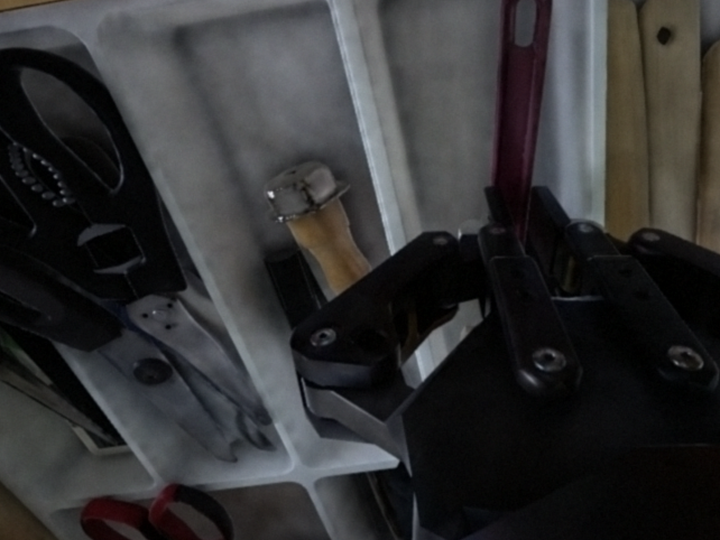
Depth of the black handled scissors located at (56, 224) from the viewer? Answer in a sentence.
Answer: It's about 20.4 cm away.
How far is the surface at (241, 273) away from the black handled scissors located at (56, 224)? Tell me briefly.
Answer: Around 7.8 cm.
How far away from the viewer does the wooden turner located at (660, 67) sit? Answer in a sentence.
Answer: I'd estimate 15.0 cm.
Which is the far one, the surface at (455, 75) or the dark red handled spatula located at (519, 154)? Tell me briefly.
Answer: The surface at (455, 75), by depth.
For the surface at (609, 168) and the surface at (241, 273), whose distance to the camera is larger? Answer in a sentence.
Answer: My answer is the surface at (241, 273).
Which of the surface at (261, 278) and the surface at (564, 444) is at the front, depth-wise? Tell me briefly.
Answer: Closer: the surface at (564, 444)
